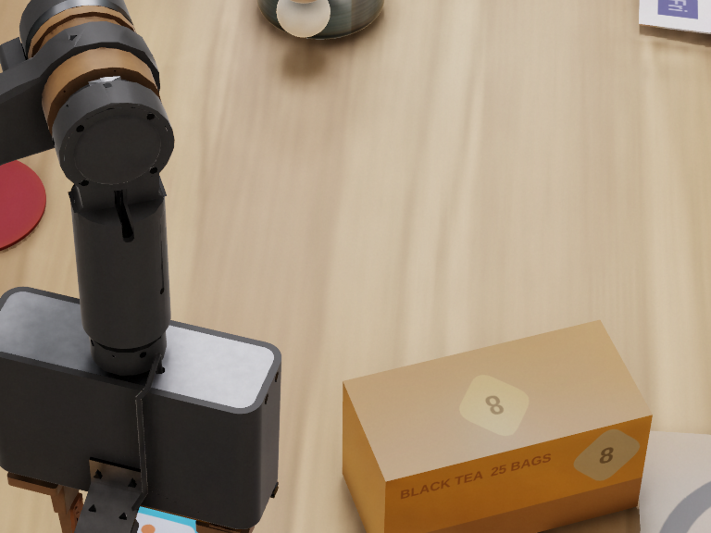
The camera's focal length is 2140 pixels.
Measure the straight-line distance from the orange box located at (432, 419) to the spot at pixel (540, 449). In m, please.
around 0.058 m

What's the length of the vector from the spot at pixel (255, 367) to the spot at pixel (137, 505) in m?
around 0.096 m

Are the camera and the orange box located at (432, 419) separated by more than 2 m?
no

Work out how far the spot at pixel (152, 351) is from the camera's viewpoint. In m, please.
around 1.005 m

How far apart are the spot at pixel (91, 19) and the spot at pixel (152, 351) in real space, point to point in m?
around 0.159 m

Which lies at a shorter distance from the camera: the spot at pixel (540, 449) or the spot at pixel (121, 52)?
the spot at pixel (121, 52)

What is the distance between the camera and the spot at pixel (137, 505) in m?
around 1.047 m

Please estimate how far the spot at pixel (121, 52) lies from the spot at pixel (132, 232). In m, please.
around 0.088 m

